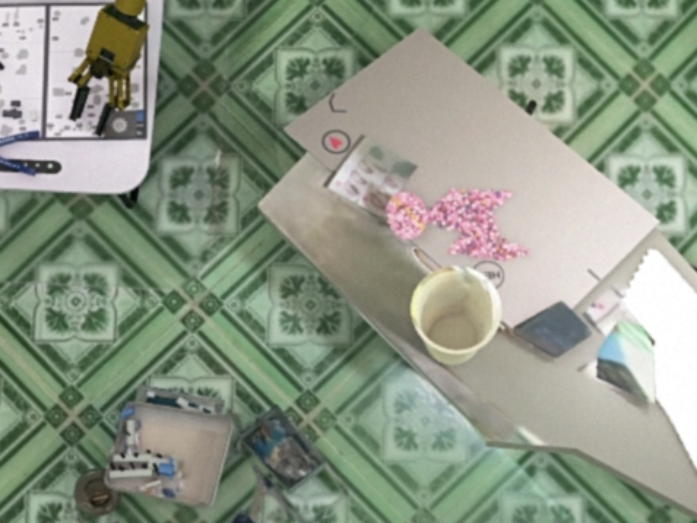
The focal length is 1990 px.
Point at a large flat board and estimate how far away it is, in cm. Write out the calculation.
Position in the image: (406, 110)
Endpoints: (359, 72), (599, 281)
Apparent span = √((599 − 359)² + (281 − 72)²) = 318 px
Actual span ≈ 58.0 cm
Depth = focal length × actual span / apparent span = 1990 × 58.0 / 318 = 363.0 cm
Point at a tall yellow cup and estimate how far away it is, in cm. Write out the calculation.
Position in the image: (440, 313)
Endpoints: (435, 271), (477, 349)
Apparent span = √((477 − 435)² + (349 − 271)²) = 89 px
Actual span ≈ 15.1 cm
Depth = focal length × actual span / apparent span = 1990 × 15.1 / 89 = 337.6 cm
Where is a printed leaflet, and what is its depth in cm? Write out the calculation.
Position in the image: (360, 184)
Endpoints: (349, 203), (389, 150)
Apparent span = √((389 − 349)² + (203 − 150)²) = 66 px
Actual span ≈ 12.0 cm
Depth = focal length × actual span / apparent span = 1990 × 12.0 / 66 = 361.8 cm
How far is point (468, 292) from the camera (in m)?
3.412
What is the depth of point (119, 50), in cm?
343.5
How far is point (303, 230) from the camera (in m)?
3.563
